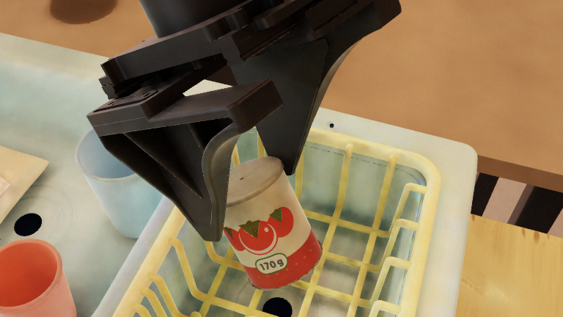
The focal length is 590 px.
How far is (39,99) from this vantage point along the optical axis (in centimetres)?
41.7

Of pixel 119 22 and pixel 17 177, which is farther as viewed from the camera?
pixel 119 22

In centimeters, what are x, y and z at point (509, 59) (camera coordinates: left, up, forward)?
(-23.5, 10.1, 60.4)

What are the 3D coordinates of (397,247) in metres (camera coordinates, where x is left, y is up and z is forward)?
(-0.072, -0.055, 0.364)

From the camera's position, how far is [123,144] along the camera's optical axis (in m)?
0.266

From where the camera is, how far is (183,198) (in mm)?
282

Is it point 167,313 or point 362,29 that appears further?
point 167,313

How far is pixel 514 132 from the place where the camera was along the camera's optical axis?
53.5 centimetres

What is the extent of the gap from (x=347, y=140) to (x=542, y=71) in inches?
13.48

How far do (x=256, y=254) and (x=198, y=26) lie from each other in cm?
14.0

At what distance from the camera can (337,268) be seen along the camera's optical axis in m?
0.357

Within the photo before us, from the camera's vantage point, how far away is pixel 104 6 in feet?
2.175

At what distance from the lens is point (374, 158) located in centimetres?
34.6

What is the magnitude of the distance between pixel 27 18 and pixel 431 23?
444mm

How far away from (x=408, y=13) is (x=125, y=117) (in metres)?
0.492

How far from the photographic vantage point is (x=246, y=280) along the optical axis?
351 millimetres

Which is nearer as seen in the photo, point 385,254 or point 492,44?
point 385,254
